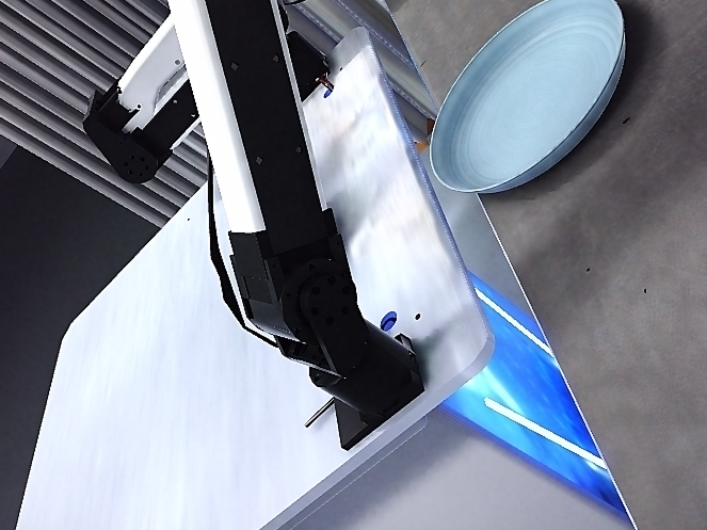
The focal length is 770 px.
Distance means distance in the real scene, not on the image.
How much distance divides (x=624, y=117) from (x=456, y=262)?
6.63 inches

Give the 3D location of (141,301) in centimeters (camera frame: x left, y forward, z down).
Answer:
(30.6, 112.2, 5.2)

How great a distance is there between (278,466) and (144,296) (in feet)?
1.764

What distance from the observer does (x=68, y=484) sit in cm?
96.2

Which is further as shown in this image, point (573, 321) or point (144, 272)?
point (144, 272)

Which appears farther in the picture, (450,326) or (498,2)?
(498,2)

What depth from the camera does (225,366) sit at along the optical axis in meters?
0.824

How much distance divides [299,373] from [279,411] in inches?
1.48

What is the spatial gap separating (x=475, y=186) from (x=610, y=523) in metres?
0.517

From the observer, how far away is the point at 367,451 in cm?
59.1

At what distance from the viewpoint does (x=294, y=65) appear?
1.034 m

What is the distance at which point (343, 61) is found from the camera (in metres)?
1.040

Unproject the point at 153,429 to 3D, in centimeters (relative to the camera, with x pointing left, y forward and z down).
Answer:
(22.5, 87.2, 18.4)

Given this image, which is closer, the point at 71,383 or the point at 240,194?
the point at 240,194

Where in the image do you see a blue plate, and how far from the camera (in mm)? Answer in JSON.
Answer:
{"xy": [550, 106], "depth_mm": 631}

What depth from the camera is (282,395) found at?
0.712 metres

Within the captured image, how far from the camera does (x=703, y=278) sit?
442 mm

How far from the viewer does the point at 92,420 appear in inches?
40.05
